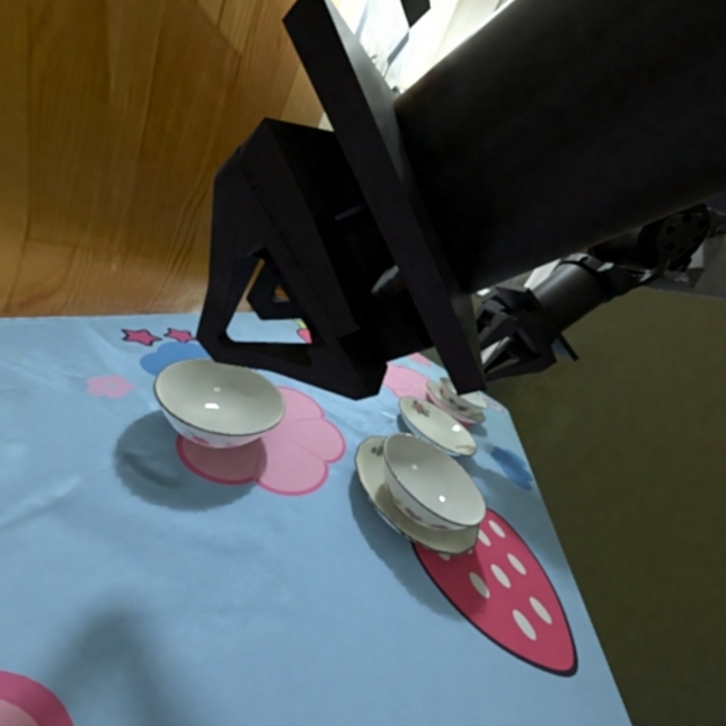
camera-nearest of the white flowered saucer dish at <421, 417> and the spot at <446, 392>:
the white flowered saucer dish at <421, 417>
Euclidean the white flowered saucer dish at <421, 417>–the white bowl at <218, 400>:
28.0 cm
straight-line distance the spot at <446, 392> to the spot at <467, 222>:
43.6 cm
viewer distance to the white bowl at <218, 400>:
22.3 cm
